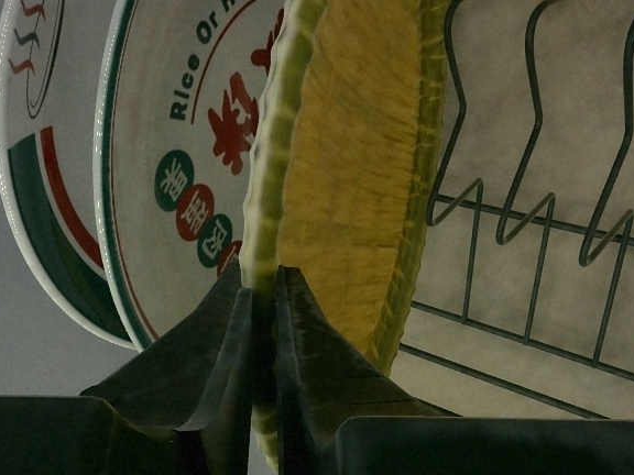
The camera sees the black wire dish rack at (585, 361) at a depth of 305 millimetres.
In this image, the depth of the spot at (142, 29) is roughly 163 millimetres.
Given the spot at (329, 362) and the spot at (170, 11), the farther one from the lens is the spot at (170, 11).
Seen from the camera, the spot at (568, 290) lies further off than the spot at (7, 132) by about 153 millimetres.
Measured from the camera, the spot at (36, 308) is 301 millimetres away.
From the viewpoint of this photo, the spot at (410, 148) is 268 millimetres away.
